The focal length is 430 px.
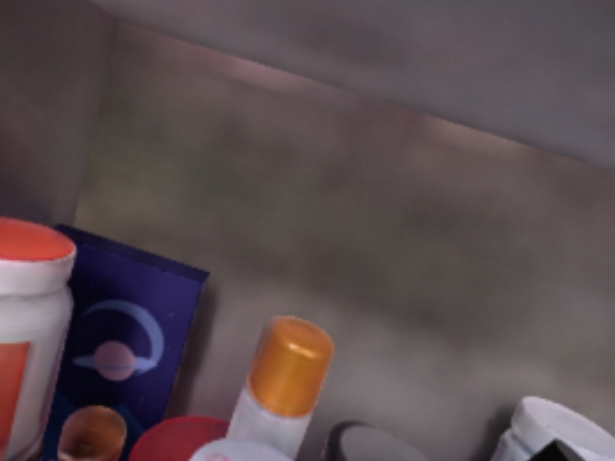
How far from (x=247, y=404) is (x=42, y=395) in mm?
97

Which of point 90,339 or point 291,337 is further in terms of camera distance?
point 90,339

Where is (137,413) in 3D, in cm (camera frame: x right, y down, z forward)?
(-10.9, 11.8, 25.9)

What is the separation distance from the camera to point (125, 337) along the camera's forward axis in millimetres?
250

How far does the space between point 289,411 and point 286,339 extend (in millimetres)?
36

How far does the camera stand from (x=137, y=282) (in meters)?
0.24

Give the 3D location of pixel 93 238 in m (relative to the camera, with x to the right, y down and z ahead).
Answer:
(-0.135, 0.008, 0.254)

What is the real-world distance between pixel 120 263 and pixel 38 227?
2.49 inches

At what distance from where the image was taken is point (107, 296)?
245mm

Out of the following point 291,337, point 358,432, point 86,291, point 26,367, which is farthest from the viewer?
point 358,432

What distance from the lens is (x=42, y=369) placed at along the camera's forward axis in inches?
6.56

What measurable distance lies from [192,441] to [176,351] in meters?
0.05

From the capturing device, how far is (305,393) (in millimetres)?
214

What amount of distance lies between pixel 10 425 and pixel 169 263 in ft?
0.39

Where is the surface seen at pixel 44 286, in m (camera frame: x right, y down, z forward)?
(-0.104, 0.024, 0.158)

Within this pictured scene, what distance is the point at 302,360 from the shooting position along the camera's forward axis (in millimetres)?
209

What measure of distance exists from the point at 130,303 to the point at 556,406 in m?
0.27

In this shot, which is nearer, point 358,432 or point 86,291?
point 86,291

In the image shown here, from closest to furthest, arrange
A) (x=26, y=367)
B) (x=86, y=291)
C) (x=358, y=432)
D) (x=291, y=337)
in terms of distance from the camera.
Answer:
(x=26, y=367) → (x=291, y=337) → (x=86, y=291) → (x=358, y=432)

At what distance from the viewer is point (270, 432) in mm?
214

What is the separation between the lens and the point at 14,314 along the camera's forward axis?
15.0cm

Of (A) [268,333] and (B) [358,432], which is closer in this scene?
(A) [268,333]

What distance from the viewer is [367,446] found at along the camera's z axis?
27.1cm
